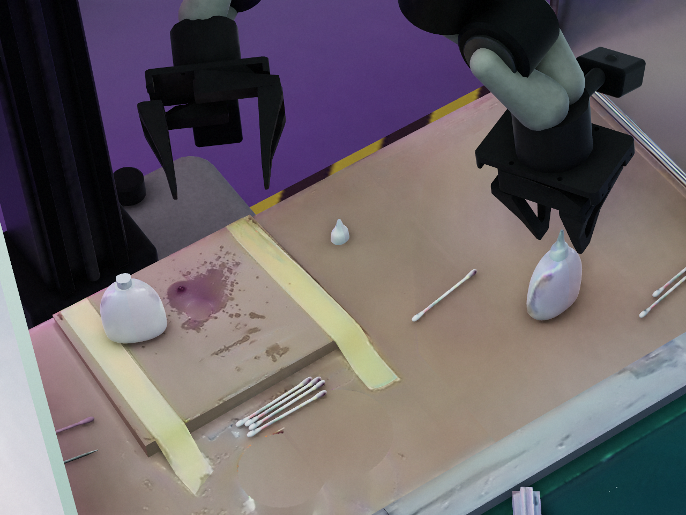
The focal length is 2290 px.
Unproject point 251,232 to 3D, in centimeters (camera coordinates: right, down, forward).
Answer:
(-7.4, -2.1, 186.6)

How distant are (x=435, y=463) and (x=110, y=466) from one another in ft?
0.808

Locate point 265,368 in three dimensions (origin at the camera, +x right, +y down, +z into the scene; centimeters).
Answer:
(-6.0, 8.6, 177.0)

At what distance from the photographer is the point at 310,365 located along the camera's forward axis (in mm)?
1785

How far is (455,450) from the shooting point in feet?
5.662

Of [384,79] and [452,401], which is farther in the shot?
[384,79]

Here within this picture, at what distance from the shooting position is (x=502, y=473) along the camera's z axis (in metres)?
1.709

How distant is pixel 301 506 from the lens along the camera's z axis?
5.582 feet

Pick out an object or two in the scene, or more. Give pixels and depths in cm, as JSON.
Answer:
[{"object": "white plastic bottle", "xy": [554, 286], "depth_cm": 176.8}]

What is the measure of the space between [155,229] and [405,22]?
0.641 meters

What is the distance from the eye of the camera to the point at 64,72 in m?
2.288

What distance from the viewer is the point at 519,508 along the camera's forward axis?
66.08 inches

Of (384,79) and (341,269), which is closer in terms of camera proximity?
(341,269)

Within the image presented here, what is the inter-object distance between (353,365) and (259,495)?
13.6cm

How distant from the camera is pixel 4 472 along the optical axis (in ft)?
5.132

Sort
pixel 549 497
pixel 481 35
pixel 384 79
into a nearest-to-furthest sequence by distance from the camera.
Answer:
pixel 481 35
pixel 549 497
pixel 384 79

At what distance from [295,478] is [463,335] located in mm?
184

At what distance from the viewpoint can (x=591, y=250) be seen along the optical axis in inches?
72.59
